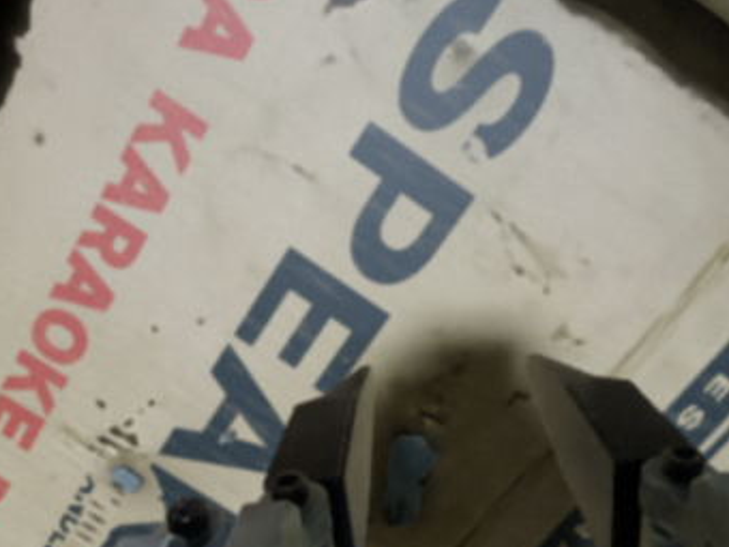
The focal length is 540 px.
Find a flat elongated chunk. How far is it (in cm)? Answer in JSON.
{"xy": [402, 485], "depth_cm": 22.3}
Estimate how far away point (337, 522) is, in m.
0.083
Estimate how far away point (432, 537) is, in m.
0.235
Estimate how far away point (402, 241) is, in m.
0.203
